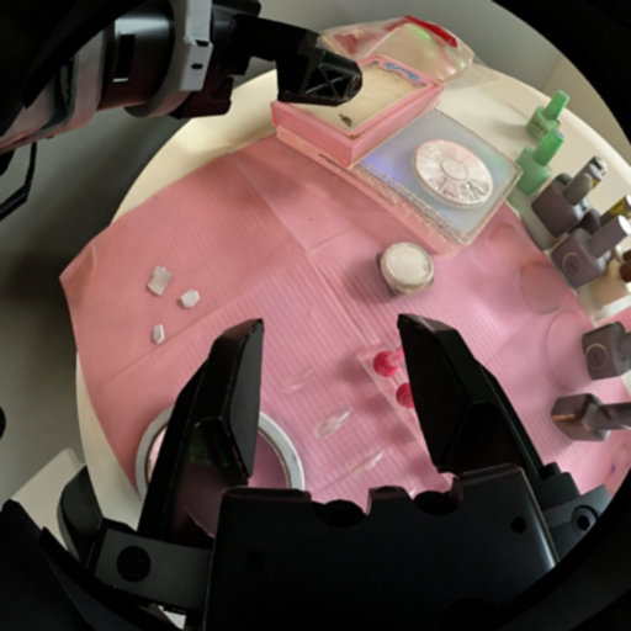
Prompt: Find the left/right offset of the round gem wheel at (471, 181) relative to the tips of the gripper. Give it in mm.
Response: right by 98 millimeters

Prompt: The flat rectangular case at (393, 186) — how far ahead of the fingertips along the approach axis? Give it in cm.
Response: about 10.8 centimeters

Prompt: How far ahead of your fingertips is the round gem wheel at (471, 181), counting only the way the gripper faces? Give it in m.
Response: about 0.102 meters

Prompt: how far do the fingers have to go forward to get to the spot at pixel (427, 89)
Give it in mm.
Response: about 158 millimeters

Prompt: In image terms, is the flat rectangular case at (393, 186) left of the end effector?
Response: no

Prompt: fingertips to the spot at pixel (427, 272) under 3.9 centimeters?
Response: no

